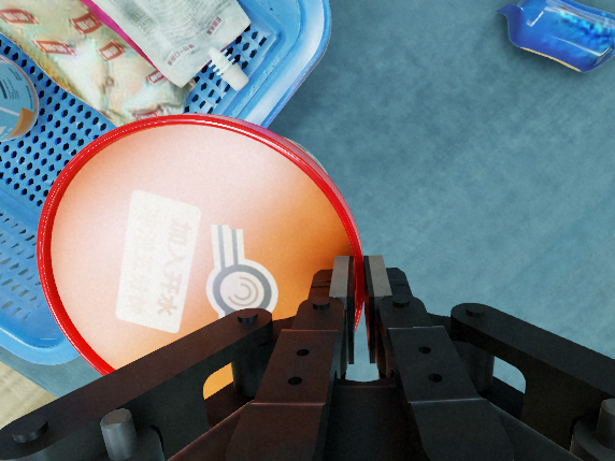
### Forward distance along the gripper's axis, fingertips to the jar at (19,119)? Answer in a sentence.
Along the gripper's pointing direction, the jar at (19,119) lies ahead of the fingertips by 0.222 m.

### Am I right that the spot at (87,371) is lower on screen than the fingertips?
Yes.

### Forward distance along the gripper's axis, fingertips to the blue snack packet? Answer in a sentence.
Along the gripper's pointing direction, the blue snack packet lies ahead of the fingertips by 0.214 m.

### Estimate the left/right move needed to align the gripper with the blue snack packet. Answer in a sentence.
The lateral offset of the blue snack packet from the gripper fingertips is 0.154 m to the right.

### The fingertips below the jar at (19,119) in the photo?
Yes.

